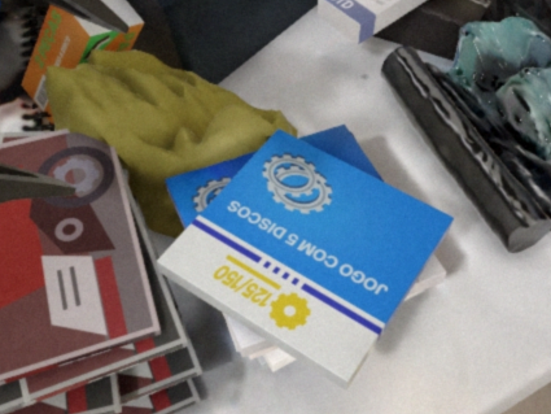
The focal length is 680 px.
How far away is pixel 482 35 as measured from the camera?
562mm

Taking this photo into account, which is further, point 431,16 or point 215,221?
point 431,16

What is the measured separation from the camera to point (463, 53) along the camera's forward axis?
0.569 m

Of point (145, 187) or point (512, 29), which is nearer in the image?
point (145, 187)

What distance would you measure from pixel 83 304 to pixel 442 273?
8.07 inches

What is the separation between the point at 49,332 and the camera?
0.363 metres

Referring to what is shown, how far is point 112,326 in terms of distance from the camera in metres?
0.367

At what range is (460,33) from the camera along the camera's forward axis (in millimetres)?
566

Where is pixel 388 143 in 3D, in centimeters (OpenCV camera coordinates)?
(9.3, -5.2, 55.5)

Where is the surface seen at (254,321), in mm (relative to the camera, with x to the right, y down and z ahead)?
(-11, 61, 364)

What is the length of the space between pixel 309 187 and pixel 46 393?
18.8 cm

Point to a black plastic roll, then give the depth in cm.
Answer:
(463, 133), 51.0 cm

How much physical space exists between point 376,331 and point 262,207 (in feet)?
0.337

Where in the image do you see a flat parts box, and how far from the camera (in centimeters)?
[346, 249], 39.1 centimeters

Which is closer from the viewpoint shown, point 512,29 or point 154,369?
point 154,369

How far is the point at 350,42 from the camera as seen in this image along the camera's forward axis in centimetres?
62.8

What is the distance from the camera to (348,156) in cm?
44.7

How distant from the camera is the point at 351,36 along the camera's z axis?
0.555 m

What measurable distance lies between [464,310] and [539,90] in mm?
196
